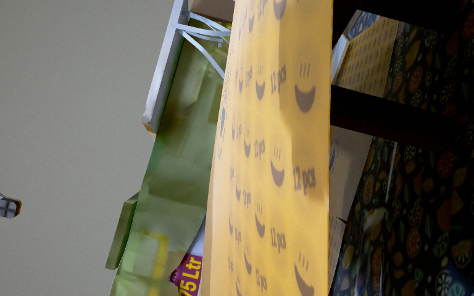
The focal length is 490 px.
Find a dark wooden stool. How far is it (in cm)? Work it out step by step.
Pixel: (387, 116)
Edges: (383, 138), (393, 101)
Size in the image = √((393 - 383)² + (138 - 101)²) = 38 px
Actual size ≈ 4.5 cm
Depth = focal length × actual size / size in the image = 490 × 4.5 / 38 = 58.0 cm
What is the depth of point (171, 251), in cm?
125.3
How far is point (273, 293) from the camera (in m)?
0.20
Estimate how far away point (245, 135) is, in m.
0.24
